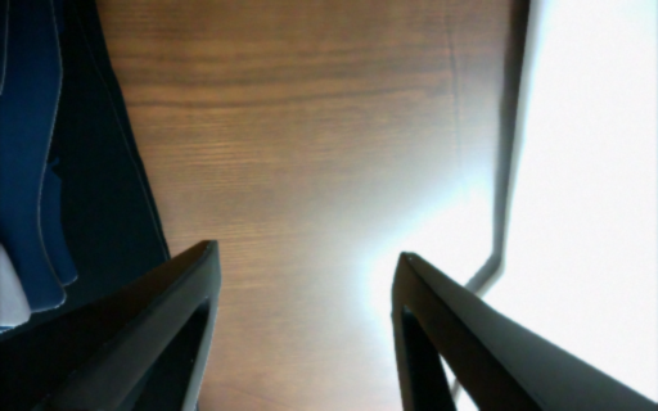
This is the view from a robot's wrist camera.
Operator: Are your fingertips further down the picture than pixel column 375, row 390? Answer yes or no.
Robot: no
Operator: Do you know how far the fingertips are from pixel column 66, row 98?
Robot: approximately 0.132 m
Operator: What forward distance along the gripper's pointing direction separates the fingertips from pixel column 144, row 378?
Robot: approximately 0.061 m
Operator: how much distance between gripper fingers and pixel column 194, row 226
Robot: approximately 0.118 m
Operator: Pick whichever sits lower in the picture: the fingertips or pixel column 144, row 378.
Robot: pixel column 144, row 378
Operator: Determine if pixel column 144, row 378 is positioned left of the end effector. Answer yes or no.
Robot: yes
